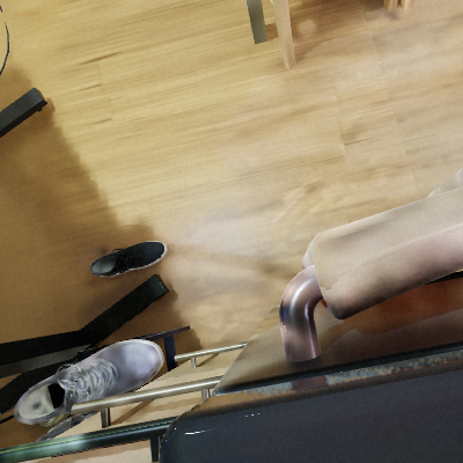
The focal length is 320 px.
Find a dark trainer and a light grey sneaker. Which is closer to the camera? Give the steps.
Dark trainer: pixel (151, 257), depth ≈ 104.1 cm
Light grey sneaker: pixel (37, 404), depth ≈ 68.2 cm
Depths: 68.2 < 104.1
Answer: light grey sneaker
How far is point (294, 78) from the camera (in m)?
1.162
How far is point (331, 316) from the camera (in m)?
0.289
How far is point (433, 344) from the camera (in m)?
0.153
